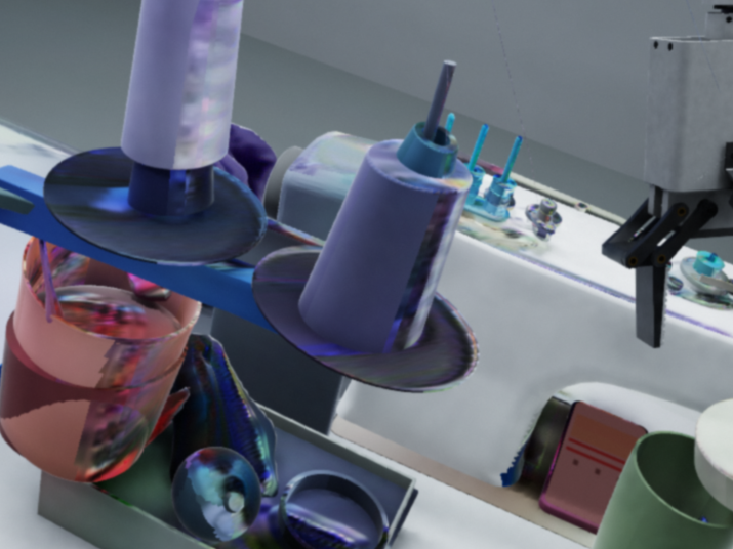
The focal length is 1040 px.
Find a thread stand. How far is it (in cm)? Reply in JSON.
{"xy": [236, 225], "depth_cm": 63.4}
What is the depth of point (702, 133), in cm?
64.3
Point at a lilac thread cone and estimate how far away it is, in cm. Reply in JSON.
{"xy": [193, 17], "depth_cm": 55.1}
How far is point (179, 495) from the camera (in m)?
0.740
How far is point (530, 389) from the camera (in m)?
0.889
